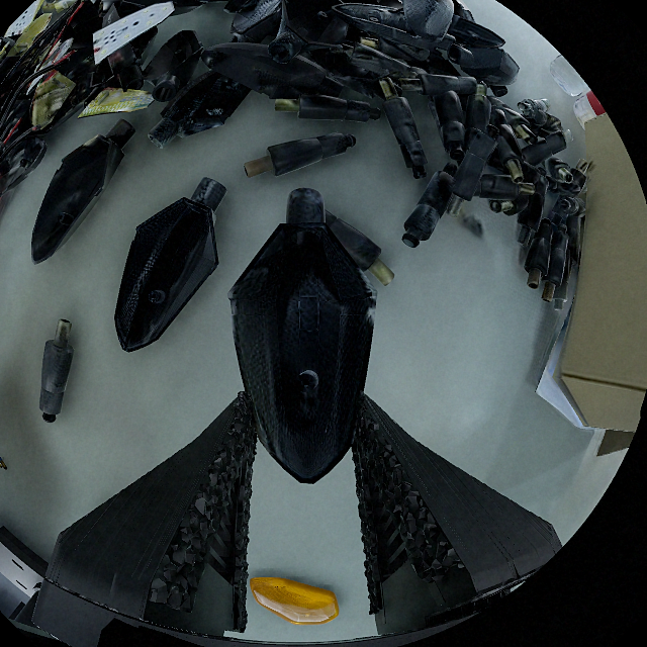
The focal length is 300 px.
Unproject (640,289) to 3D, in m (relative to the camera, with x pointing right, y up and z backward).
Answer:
(0.215, 0.023, -0.118)

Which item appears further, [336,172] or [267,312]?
[336,172]

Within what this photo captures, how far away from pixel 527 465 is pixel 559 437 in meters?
0.048

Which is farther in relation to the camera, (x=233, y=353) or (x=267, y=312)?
(x=233, y=353)

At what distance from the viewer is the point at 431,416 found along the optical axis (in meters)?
0.175

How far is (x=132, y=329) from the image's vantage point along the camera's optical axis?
13.7 centimetres

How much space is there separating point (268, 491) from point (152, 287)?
13.6 centimetres

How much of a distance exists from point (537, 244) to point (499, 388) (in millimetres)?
113

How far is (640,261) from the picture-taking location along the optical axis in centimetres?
12.1

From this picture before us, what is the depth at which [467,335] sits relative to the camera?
0.181 m

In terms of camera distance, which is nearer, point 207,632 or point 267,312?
point 207,632

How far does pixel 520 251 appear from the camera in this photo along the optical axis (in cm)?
19.1

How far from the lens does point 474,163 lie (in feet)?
0.483

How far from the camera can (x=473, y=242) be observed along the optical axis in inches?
7.20

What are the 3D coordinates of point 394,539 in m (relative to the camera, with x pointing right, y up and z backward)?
(0.018, -0.054, -0.060)

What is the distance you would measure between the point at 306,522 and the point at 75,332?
0.188m

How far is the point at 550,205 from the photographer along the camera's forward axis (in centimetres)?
20.1

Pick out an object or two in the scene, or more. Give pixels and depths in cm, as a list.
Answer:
- connector sleeve (56,350): 12.1 cm
- black lamp housing (216,89): 13.6 cm
